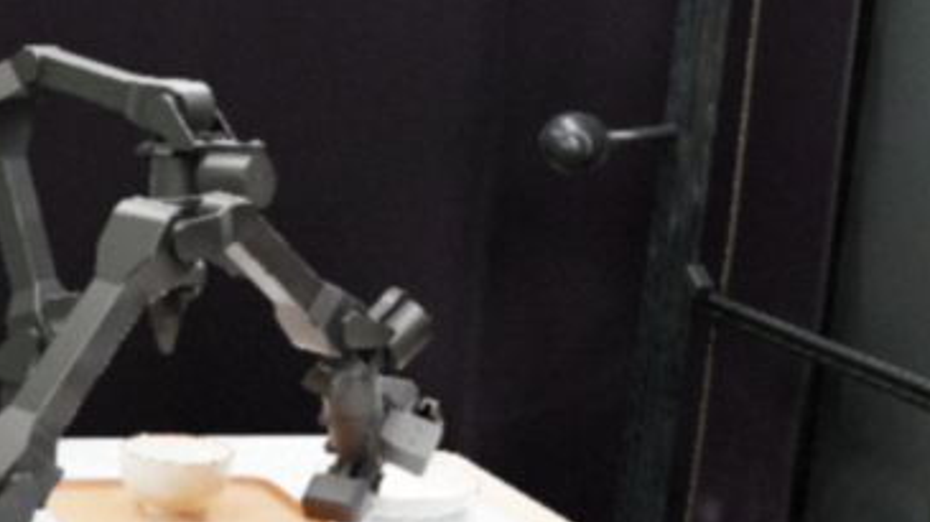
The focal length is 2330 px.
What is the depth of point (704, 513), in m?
3.840
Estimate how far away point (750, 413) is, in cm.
378.2
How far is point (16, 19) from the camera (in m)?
3.279
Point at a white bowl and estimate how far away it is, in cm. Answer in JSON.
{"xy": [174, 477], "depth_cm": 230.4}
